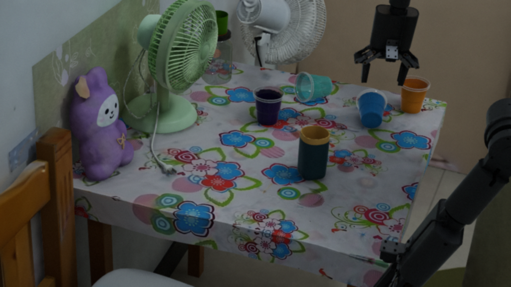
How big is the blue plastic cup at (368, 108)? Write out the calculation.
Physical size ~ 10.0 cm
Edge pixels: (364, 126), (374, 89)
Apparent size = sqrt((374 - 364)**2 + (126 - 89)**2) = 38 px
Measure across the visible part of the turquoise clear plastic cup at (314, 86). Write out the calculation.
Physical size ~ 9.9 cm
Edge pixels: (294, 86), (332, 86)
Apparent size = 332 - 294 = 38 px
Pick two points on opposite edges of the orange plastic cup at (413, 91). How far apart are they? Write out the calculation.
Physical size ~ 10.0 cm
Edge pixels: (405, 112), (419, 76)
Apparent size = sqrt((419 - 405)**2 + (112 - 76)**2) = 39 px
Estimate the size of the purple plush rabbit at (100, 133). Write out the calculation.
Physical size ~ 22.3 cm
Edge pixels: (82, 75), (113, 173)
Apparent size = sqrt((113 - 82)**2 + (173 - 75)**2) = 103 px
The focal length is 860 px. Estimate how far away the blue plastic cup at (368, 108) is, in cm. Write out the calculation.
Distance = focal length * physical size / apparent size = 860 * 10.0 / 38 = 226.3 cm
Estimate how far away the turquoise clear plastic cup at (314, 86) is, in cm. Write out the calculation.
Distance = focal length * physical size / apparent size = 860 * 9.9 / 38 = 224.1 cm
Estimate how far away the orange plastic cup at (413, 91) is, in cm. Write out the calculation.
Distance = focal length * physical size / apparent size = 860 * 10.0 / 39 = 220.5 cm
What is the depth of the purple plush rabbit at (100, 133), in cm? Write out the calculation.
Distance = focal length * physical size / apparent size = 860 * 22.3 / 103 = 186.2 cm
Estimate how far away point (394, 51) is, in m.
1.983
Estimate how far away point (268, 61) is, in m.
2.800
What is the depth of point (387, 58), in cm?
197.4
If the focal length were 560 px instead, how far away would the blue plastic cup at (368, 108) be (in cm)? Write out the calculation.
Distance = focal length * physical size / apparent size = 560 * 10.0 / 38 = 147.4 cm
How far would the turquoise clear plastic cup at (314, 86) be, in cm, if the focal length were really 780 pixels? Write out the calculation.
Distance = focal length * physical size / apparent size = 780 * 9.9 / 38 = 203.2 cm
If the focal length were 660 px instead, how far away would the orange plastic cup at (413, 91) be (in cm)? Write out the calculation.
Distance = focal length * physical size / apparent size = 660 * 10.0 / 39 = 169.2 cm
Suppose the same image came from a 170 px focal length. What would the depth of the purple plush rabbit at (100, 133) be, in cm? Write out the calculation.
Distance = focal length * physical size / apparent size = 170 * 22.3 / 103 = 36.8 cm
